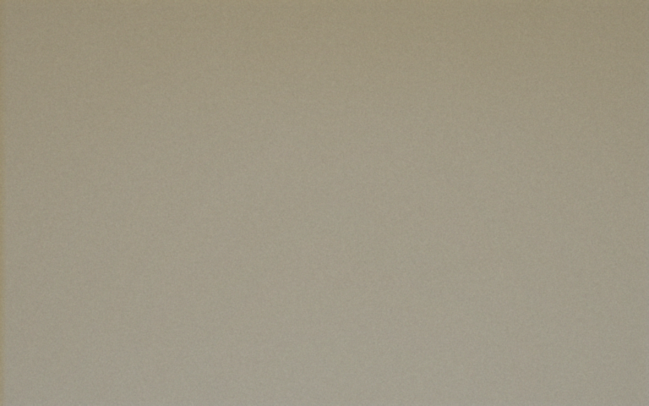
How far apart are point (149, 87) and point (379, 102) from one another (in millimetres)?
387

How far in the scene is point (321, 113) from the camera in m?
3.632

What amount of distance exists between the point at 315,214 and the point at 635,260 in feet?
1.911

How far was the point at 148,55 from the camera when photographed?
11.634 ft

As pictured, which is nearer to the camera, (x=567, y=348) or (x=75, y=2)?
(x=75, y=2)

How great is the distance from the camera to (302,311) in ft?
12.129

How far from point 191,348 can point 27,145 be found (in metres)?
0.443

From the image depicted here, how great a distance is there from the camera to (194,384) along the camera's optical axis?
144.92 inches

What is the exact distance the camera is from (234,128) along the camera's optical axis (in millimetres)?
3604

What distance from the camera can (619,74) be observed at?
3.736m

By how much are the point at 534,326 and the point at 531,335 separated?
0.016m

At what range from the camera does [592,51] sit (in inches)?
146.33

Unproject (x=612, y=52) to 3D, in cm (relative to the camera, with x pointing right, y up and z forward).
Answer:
(49.1, 25.7, 372.5)

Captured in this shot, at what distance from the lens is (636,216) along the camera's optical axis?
12.463 ft

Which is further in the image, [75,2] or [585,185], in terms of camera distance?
[585,185]

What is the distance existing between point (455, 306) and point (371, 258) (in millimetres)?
176

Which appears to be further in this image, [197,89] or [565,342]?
[565,342]

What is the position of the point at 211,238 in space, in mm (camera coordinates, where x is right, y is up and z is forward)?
(-188, -60, 3635)

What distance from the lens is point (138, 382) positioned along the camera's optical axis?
3.658m

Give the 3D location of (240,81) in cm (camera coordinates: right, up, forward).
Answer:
(-13.8, 19.9, 359.0)

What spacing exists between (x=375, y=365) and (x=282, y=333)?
6.93 inches
